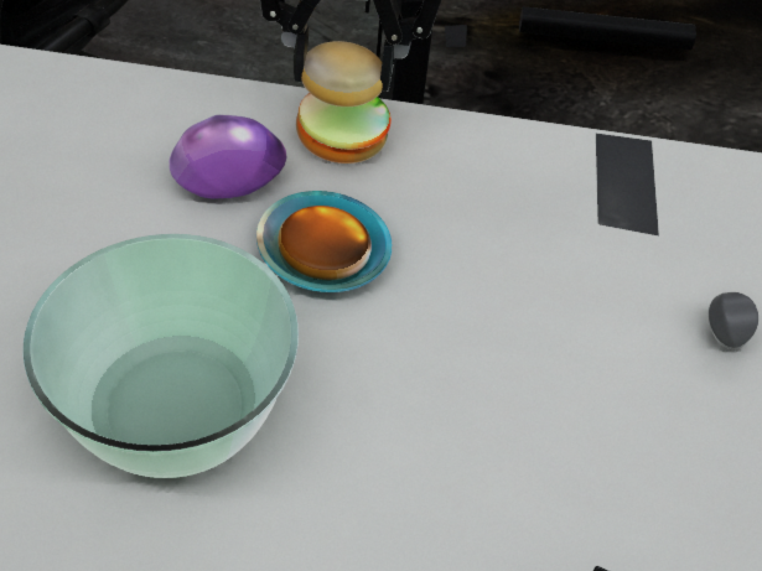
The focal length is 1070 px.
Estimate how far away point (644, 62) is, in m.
2.219
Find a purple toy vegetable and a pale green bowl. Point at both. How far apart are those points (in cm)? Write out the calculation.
Purple toy vegetable: at (214, 141), depth ≈ 77.8 cm
Pale green bowl: at (134, 339), depth ≈ 72.2 cm
Offset in the image plane ≈ 14.8 cm
Depth offset = 77.8 - 72.2 = 5.6 cm
Total distance = √(offset in the image plane² + depth offset²) = √(14.8² + 5.6²) = 15.8 cm
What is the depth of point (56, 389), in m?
0.657
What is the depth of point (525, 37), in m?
2.254
